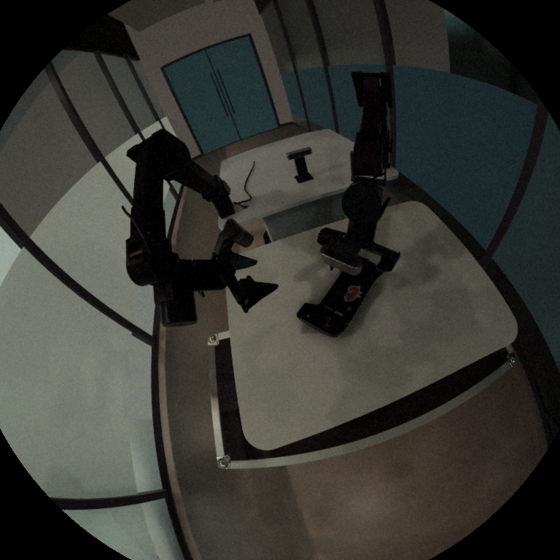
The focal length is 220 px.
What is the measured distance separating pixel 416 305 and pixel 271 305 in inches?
14.07

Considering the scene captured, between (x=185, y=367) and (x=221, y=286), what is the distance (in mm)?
1152

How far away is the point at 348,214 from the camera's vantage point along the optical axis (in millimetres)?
312

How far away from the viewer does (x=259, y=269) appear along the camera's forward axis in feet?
2.065

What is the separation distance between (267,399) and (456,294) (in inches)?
20.09

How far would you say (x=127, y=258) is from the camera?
257mm

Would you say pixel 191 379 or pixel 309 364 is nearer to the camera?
pixel 309 364

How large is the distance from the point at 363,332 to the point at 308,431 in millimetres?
238

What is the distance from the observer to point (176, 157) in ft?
1.138

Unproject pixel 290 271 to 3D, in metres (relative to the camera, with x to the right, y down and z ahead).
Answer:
(0.029, -0.023, 0.595)

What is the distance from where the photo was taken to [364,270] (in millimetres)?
488

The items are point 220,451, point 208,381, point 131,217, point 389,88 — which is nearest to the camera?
point 131,217

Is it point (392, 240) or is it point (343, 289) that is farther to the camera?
point (392, 240)

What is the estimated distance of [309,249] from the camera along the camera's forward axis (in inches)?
24.65

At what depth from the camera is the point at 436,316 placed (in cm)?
40.9

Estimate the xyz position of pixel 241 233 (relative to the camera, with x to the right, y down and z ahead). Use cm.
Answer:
(-6.1, -7.3, 33.8)

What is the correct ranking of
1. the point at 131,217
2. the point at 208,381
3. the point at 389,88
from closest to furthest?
the point at 131,217 < the point at 389,88 < the point at 208,381

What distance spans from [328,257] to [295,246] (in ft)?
0.971

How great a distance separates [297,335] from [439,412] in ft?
1.614

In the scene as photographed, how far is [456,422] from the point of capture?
0.672m

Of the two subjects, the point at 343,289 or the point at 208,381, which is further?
the point at 208,381

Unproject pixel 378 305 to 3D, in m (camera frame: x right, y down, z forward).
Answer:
(0.229, 0.060, 0.469)

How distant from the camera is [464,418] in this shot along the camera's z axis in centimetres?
66.4
